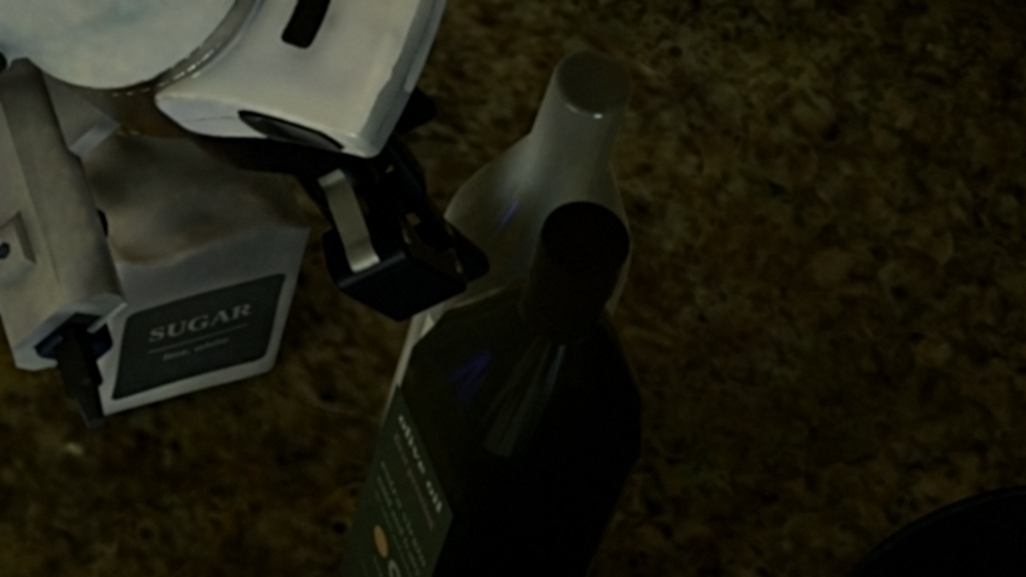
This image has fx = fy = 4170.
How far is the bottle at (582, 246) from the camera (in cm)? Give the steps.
Actual size ~ 4.0 cm
Edges: (558, 310), (599, 204)
Size in the image = sqrt((599 - 558)**2 + (310 - 204)**2) = 114 px
Distance from the camera = focal length * actual size / size in the image = 4170 * 4.0 / 114 = 146.3 cm
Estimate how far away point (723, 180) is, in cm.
187.3
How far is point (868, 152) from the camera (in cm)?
189.6
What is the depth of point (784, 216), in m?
1.869
